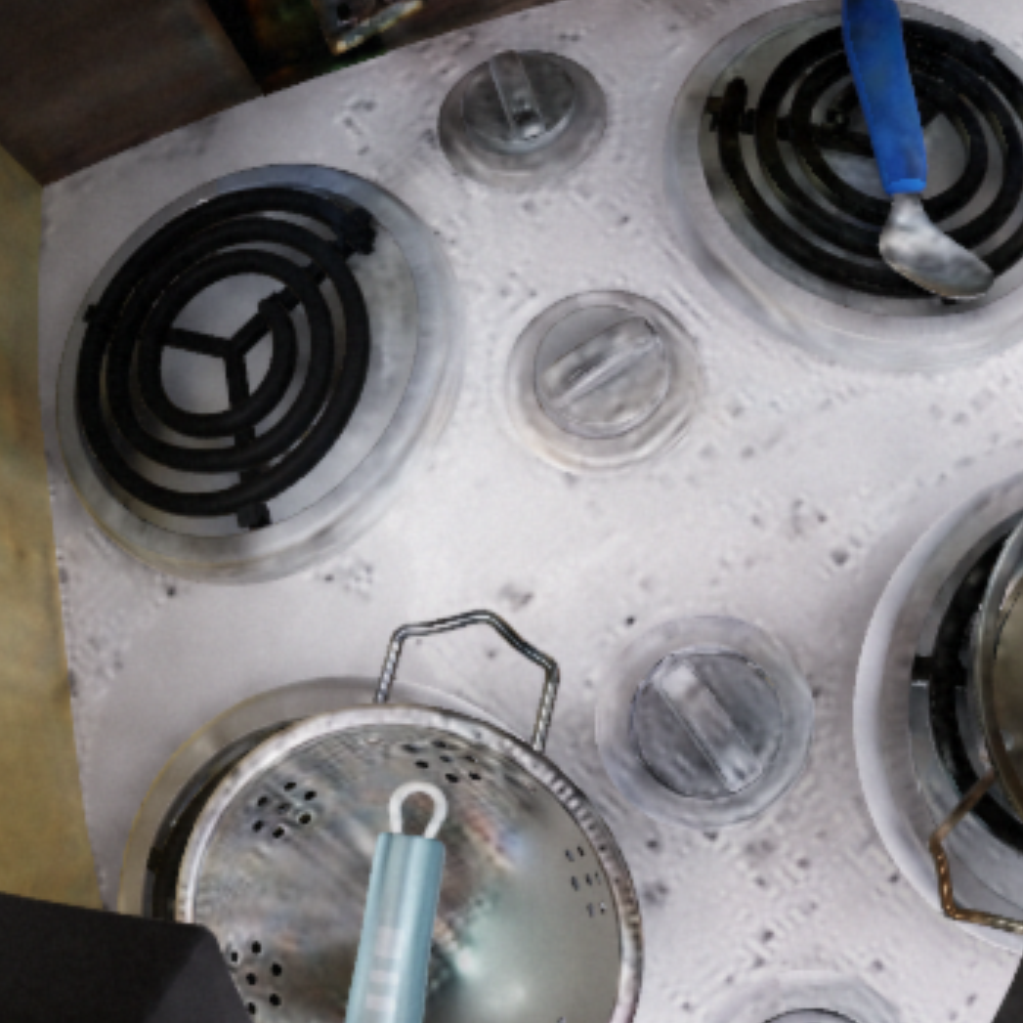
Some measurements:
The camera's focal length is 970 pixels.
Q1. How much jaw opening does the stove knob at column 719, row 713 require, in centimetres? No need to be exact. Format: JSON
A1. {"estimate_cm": 4}

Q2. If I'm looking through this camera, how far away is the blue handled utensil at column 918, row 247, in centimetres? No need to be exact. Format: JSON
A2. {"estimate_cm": 24}

